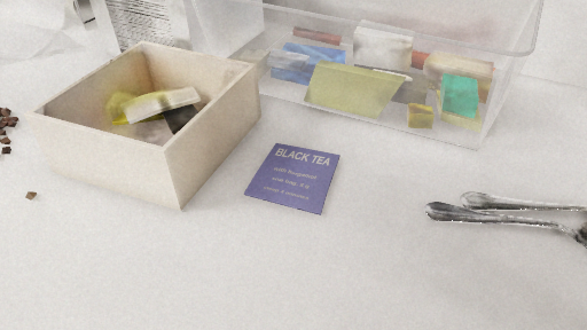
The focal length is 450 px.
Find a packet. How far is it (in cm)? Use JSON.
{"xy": [154, 104], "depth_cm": 43.0}
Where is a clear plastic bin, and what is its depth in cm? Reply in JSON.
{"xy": [290, 47], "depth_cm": 43.1}
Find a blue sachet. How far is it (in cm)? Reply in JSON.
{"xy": [307, 173], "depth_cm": 39.6}
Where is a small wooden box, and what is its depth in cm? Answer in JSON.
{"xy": [88, 132], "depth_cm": 33.9}
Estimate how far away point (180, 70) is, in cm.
45.8
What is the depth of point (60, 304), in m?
0.29
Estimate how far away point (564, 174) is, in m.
0.41
